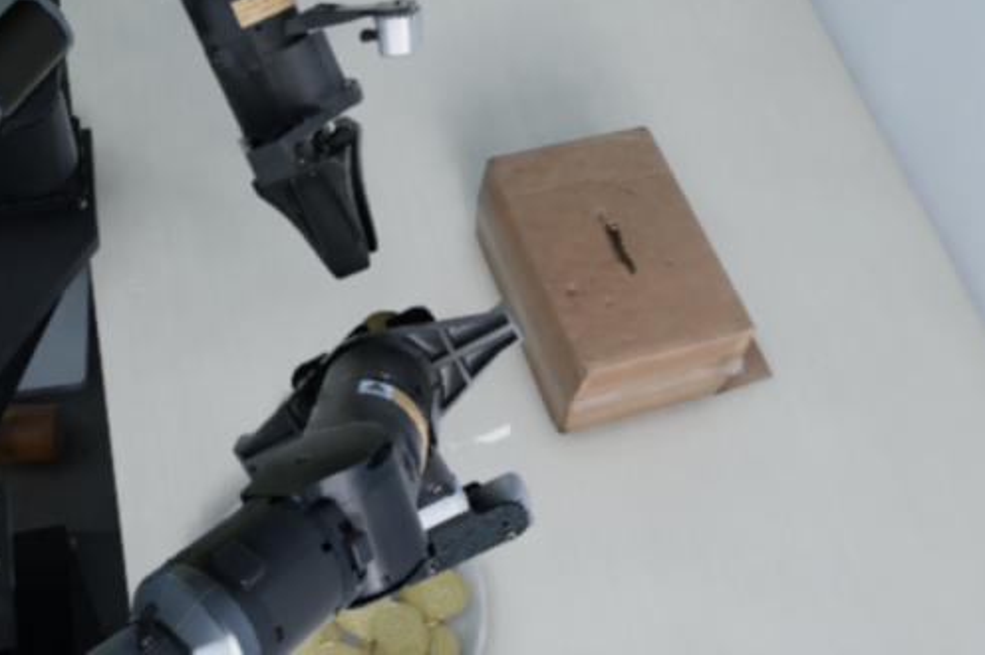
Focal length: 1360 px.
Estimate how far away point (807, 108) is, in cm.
124.0
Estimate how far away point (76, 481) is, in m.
1.761
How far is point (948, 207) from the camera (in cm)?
114.6
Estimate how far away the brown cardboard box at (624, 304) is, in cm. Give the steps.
Real size ≈ 21.5 cm
Edges: (558, 143), (666, 406)
Size in pixels = √((666 − 558)² + (406 − 143)²) = 284 px
Depth = focal length × real size ÷ size in pixels = 1360 × 21.5 ÷ 284 = 103.0 cm
